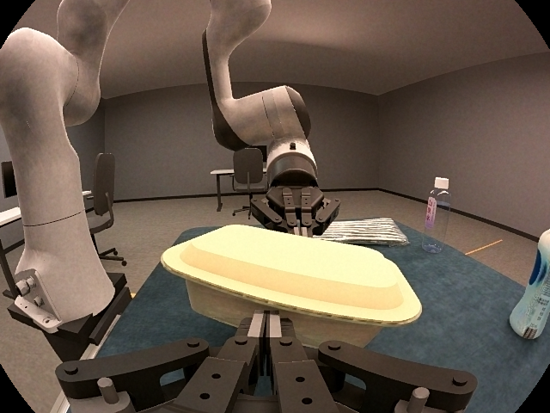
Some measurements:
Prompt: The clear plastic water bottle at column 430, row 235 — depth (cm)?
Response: 41 centimeters

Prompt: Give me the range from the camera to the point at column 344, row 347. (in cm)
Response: 7 centimeters

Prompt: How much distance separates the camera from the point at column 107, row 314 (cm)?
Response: 23 centimeters

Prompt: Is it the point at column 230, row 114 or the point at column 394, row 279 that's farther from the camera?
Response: the point at column 230, row 114

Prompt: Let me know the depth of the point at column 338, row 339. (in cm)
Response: 12 centimeters

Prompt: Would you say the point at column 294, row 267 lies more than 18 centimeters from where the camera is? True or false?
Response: false

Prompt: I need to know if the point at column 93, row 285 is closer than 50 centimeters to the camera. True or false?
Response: true

